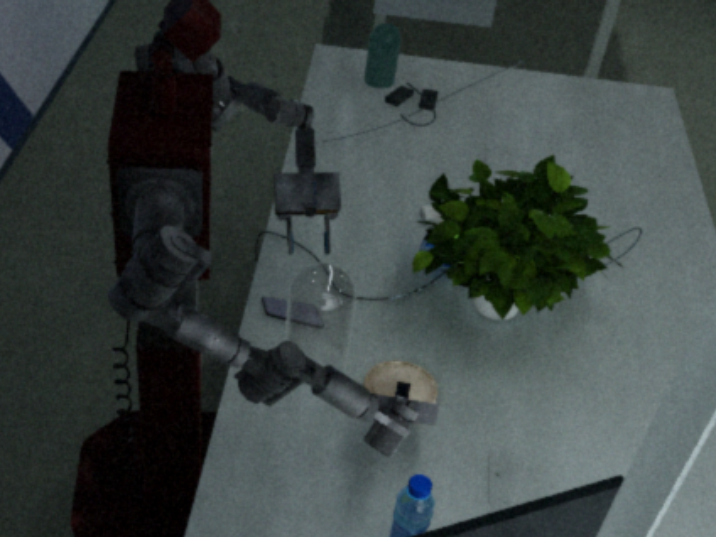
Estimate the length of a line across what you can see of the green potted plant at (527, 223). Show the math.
Real size ≈ 37.8 cm
Edge pixels: (447, 270), (587, 190)
Size in the image = √((587 - 447)² + (270 - 190)²) = 161 px
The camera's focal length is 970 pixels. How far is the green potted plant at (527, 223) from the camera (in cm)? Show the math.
Distance = focal length · real size / size in the image = 970 · 37.8 / 161 = 227.7 cm
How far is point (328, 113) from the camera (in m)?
3.002
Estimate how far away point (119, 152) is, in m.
1.645
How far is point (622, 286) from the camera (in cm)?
247.2
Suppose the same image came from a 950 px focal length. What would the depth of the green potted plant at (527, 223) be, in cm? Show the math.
Distance = focal length · real size / size in the image = 950 · 37.8 / 161 = 223.0 cm
